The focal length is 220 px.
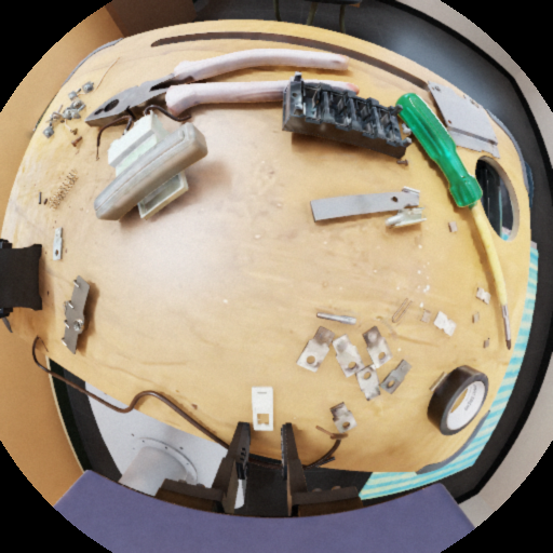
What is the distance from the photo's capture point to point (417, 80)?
11.9cm

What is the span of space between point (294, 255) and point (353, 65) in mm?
171

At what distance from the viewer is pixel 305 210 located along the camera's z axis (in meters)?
0.12

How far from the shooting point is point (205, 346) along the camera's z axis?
0.12m

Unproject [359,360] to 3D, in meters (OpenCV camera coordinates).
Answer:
(0.048, 0.048, 0.115)

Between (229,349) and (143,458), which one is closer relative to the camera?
(229,349)

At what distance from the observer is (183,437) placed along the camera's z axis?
495mm

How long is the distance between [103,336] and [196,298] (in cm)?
8.2

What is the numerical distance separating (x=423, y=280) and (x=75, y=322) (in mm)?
234

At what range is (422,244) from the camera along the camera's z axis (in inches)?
4.62

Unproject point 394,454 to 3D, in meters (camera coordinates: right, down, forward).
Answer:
(0.096, 0.144, 0.120)

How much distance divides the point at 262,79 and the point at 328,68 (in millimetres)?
52

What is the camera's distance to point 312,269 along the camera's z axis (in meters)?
0.12

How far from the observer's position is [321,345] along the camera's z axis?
0.376ft

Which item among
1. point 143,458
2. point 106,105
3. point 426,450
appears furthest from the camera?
point 143,458

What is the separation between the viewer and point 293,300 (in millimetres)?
117

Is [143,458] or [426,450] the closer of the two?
[426,450]

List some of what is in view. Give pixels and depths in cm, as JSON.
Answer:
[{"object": "pliers", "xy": [175, 88], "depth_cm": 9.8}, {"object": "grey metal cover plate", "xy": [472, 135], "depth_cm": 11.1}, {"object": "white rectangular plate", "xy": [261, 405], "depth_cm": 11.4}, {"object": "dark brown wire", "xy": [194, 422], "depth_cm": 11.3}, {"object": "black ribbed block", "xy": [365, 121], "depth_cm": 10.9}, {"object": "white electrical component", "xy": [165, 157], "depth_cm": 8.6}]
